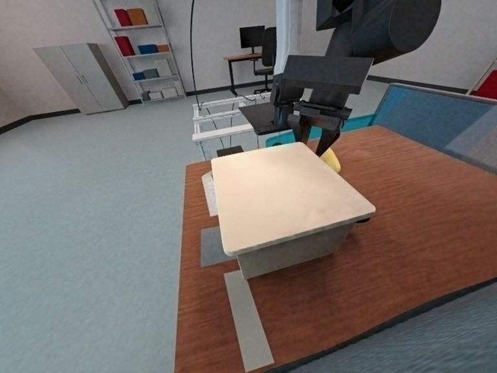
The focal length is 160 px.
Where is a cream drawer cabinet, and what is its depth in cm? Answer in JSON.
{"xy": [277, 197], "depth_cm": 16.9}
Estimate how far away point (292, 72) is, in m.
0.19
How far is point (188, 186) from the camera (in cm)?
35.3
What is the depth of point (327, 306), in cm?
17.8
